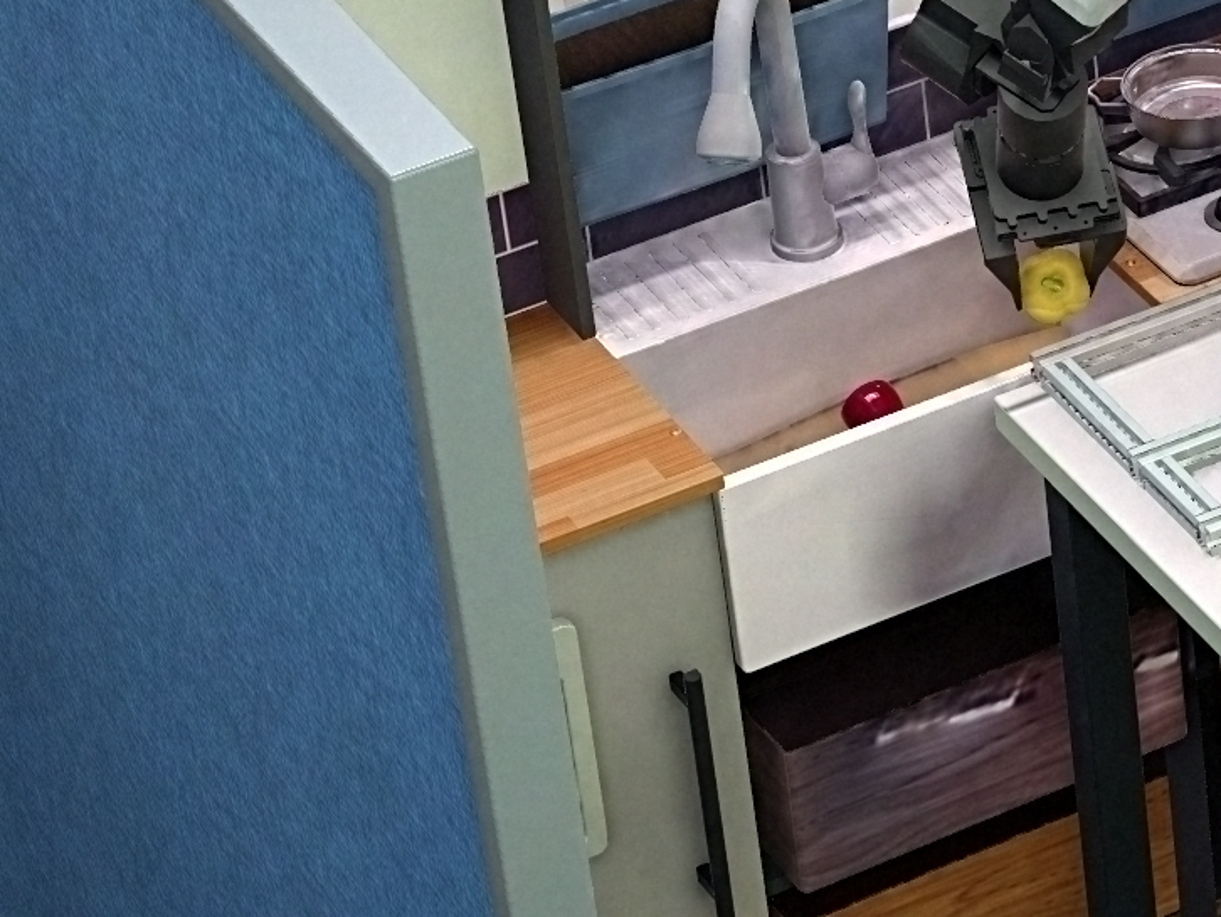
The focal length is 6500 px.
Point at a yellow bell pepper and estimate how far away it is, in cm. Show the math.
Pixel: (1050, 271)
Endpoints: (1042, 252), (1064, 317)
Size in pixels = √((1064 - 1042)² + (317 - 252)²) = 69 px
Actual size ≈ 4.5 cm
Distance from the camera = focal length · actual size / size in pixels = 6500 · 4.5 / 69 = 423.9 cm
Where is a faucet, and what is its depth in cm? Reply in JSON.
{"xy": [725, 133], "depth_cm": 414.0}
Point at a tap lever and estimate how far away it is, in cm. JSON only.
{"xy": [848, 157], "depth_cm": 431.3}
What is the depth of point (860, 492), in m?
4.183
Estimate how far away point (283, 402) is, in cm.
322.5
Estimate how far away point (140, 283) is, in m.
3.407
